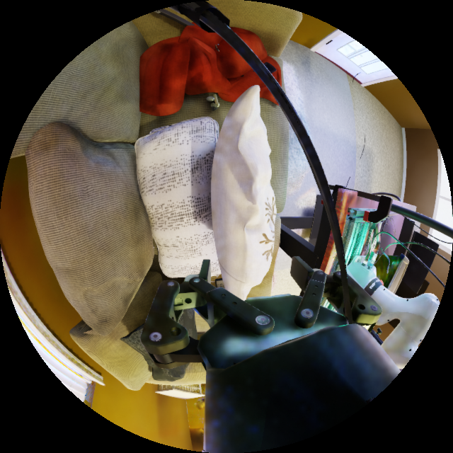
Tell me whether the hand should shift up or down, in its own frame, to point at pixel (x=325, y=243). down
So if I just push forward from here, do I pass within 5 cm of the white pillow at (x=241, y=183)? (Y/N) N
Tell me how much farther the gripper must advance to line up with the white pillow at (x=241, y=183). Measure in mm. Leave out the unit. 67
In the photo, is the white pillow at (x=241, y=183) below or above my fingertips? above
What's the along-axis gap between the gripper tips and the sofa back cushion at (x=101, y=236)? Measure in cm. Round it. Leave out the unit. 13
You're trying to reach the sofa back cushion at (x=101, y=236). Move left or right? left
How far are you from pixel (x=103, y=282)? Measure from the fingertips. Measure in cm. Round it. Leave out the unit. 38
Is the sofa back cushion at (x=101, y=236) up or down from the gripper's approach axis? down
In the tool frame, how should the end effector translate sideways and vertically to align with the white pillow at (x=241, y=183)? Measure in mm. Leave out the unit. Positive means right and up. [-5, 86]
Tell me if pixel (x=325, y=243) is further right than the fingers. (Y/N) Y
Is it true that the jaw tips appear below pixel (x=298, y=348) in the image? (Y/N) N
